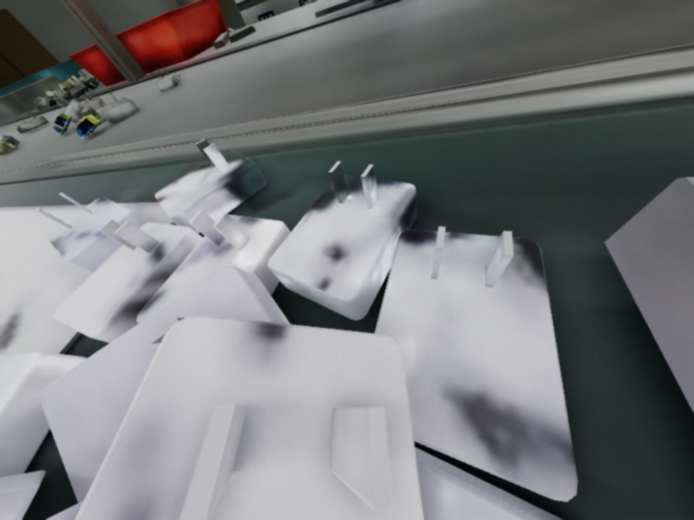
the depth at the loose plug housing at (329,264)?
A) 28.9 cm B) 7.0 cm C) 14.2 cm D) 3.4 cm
B) 7.0 cm
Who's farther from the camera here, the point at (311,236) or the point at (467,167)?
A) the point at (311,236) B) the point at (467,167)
B) the point at (467,167)
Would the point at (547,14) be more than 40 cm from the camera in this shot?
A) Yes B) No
B) No
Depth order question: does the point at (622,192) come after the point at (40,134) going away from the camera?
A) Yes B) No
B) No
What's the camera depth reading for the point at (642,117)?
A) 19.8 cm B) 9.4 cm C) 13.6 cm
B) 9.4 cm
